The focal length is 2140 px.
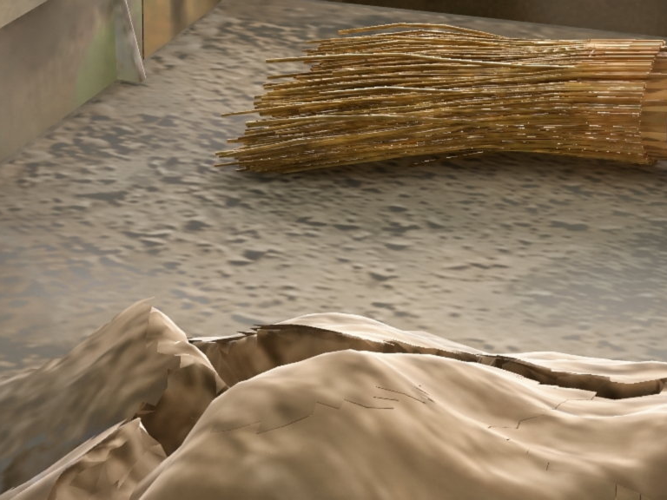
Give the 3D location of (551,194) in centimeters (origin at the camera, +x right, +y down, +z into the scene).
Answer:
(6.4, -1.6, 62.1)

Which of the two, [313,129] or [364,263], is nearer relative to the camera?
[364,263]

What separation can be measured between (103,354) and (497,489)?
0.12 metres

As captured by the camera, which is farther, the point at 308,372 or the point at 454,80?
the point at 454,80

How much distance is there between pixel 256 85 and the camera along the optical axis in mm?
701

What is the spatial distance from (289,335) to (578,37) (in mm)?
353

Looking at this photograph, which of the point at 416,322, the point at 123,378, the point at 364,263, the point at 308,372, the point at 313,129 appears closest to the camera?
the point at 308,372

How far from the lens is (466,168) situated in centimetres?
63.8

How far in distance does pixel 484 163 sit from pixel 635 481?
30.2cm

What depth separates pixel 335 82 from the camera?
632mm

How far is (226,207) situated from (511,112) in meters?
0.09

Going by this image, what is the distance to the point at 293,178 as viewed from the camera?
24.34 inches

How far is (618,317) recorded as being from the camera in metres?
0.53

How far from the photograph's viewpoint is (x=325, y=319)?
1.565 feet

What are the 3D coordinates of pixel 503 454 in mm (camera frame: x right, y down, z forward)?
(28, 34, 350)

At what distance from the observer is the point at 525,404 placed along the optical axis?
377 mm

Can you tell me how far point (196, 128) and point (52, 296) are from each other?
0.485ft

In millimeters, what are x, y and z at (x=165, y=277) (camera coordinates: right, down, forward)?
(-42, 7, 534)

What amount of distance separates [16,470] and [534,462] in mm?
116

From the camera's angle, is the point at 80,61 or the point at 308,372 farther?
the point at 80,61

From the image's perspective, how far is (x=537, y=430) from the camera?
1.206 ft

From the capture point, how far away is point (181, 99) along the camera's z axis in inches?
26.86

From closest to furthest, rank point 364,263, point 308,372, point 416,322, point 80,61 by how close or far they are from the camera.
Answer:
point 308,372
point 416,322
point 364,263
point 80,61
